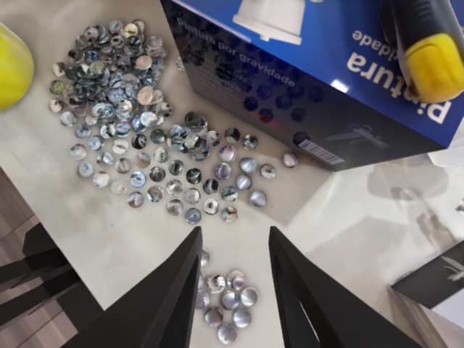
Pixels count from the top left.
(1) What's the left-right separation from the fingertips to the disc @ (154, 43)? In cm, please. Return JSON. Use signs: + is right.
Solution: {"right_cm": -9.9}
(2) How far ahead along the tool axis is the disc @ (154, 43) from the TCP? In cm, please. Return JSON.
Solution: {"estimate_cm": 21.0}
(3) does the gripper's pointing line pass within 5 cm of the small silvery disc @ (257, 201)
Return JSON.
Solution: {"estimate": false}
